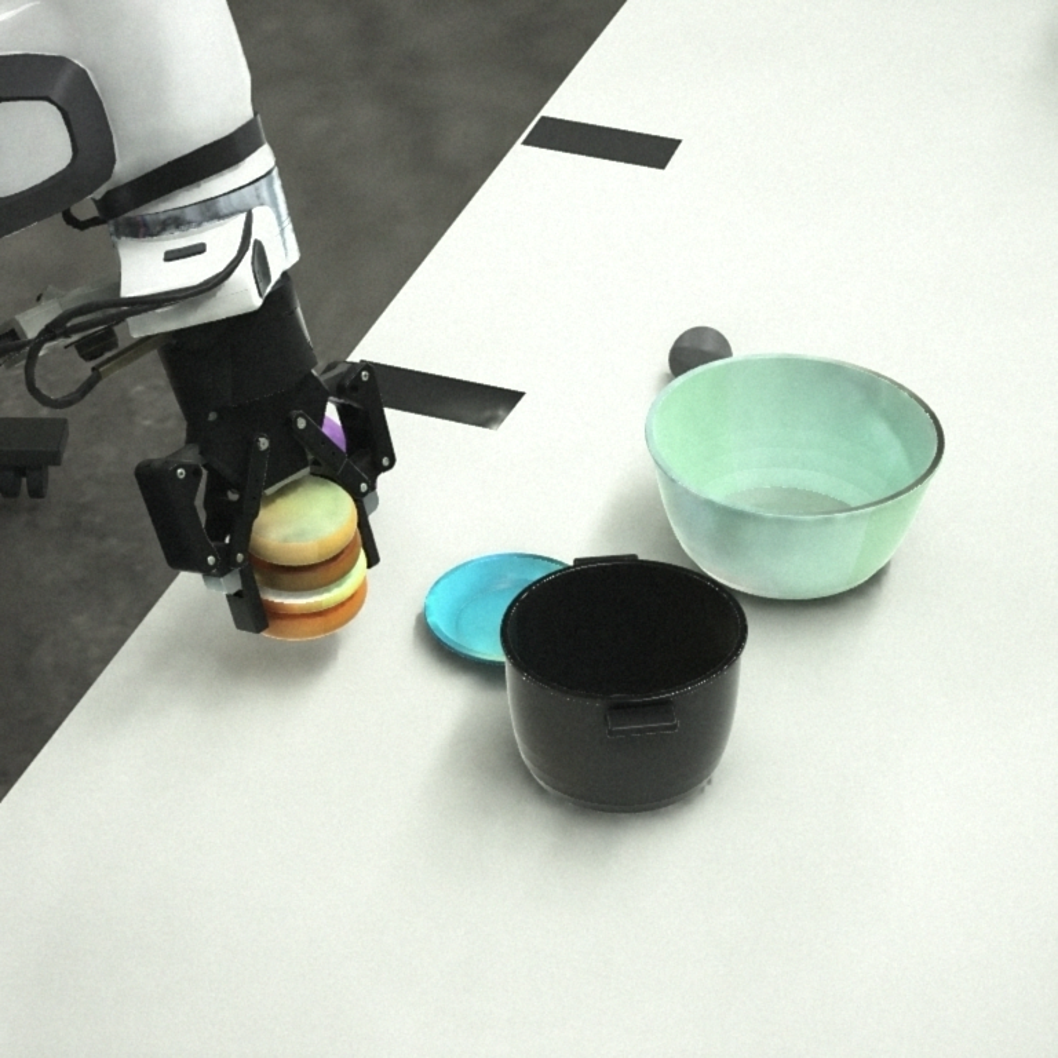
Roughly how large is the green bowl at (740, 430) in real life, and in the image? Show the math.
Physical span: about 14.6 cm
Edge pixels: (657, 475), (933, 475)
Span in pixels = 933 - 657 = 276 px
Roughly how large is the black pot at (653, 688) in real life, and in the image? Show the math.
Physical span: about 13.3 cm
Edge pixels: (596, 811), (636, 553)
Span in pixels = sqrt((636 - 596)^2 + (811 - 553)^2) = 261 px
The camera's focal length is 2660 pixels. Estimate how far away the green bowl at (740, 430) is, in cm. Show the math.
Distance = focal length * physical span / span in pixels = 2660 * 14.6 / 276 = 140.7 cm
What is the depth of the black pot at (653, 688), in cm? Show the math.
Distance = focal length * physical span / span in pixels = 2660 * 13.3 / 261 = 135.5 cm
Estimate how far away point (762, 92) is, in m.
1.965
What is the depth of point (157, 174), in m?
1.246
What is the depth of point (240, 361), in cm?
128.9
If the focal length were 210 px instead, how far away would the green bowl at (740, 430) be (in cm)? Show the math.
Distance = focal length * physical span / span in pixels = 210 * 14.6 / 276 = 11.1 cm
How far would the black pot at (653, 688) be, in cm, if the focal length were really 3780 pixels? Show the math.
Distance = focal length * physical span / span in pixels = 3780 * 13.3 / 261 = 192.6 cm
